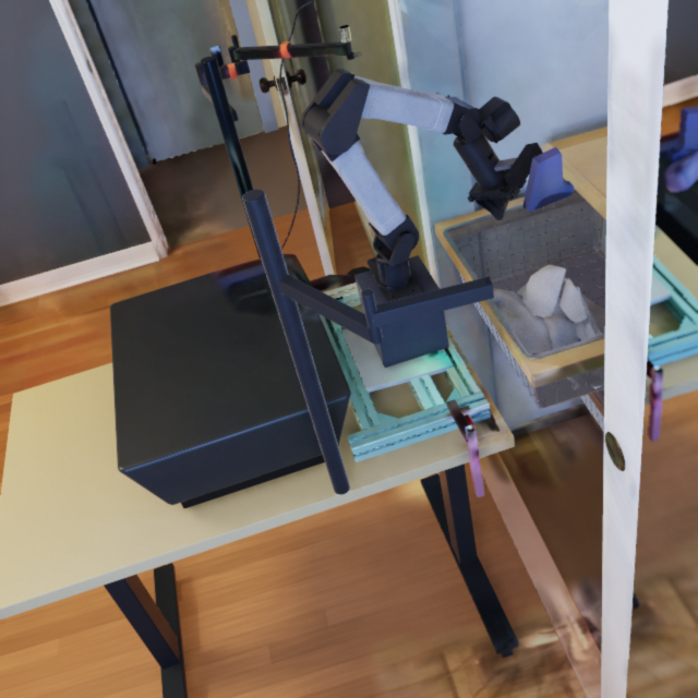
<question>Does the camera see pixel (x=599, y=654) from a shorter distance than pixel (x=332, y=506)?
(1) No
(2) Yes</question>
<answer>(1)</answer>
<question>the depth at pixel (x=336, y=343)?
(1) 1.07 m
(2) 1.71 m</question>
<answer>(2)</answer>
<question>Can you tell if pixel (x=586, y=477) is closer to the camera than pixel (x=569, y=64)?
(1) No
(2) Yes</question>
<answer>(1)</answer>
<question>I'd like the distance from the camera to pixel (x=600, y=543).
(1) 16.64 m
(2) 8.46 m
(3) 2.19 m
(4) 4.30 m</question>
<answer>(3)</answer>
